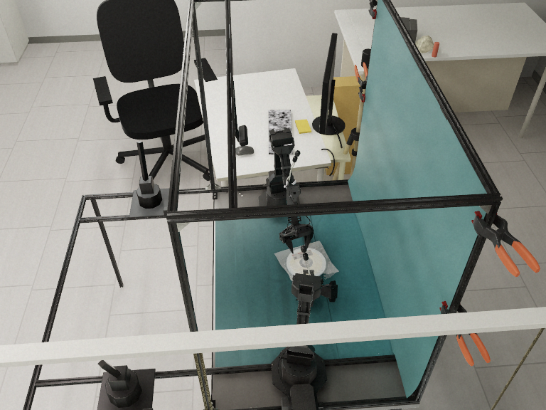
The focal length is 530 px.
> what is distance of pixel (451, 109) to the camera
A. 2.39 m B. 0.91 m C. 0.56 m D. 1.47 m
D.
> The desk monitor @ (320, 127) — depth?
A. 2.88 m B. 4.16 m
A.
> how far away is pixel (276, 303) from the camera in this shot
A. 5.19 m B. 3.41 m C. 7.90 m D. 2.24 m
D.
> What's nearer the camera in this picture, pixel (226, 399) or pixel (159, 339)?
A. pixel (159, 339) B. pixel (226, 399)
A.
> Pixel (256, 334) — depth?
A. 2.39 m B. 1.09 m
B.
